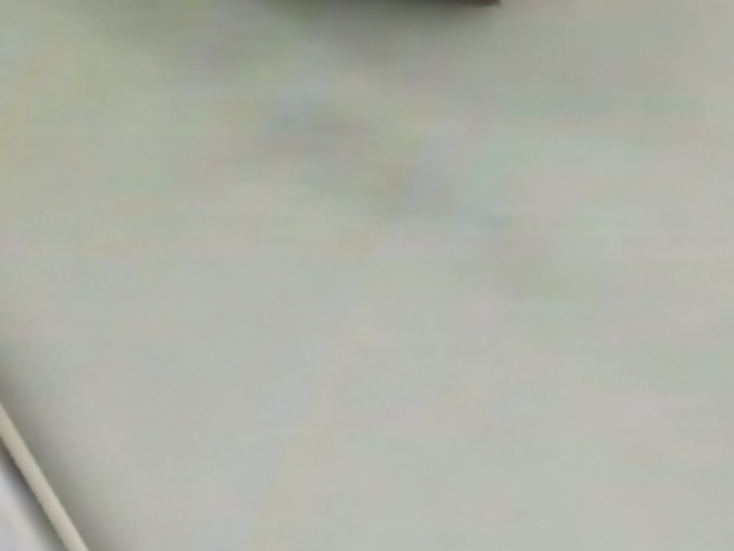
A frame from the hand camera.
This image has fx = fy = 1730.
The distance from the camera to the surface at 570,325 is 25.1 cm.
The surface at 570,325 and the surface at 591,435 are 1.7 cm apart.
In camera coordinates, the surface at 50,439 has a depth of 23.9 cm.
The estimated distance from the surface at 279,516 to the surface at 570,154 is 7.1 cm.
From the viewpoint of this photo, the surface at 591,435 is 24.6 cm away.
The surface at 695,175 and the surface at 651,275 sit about 1.8 cm from each other.
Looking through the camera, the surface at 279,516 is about 23.8 cm away.
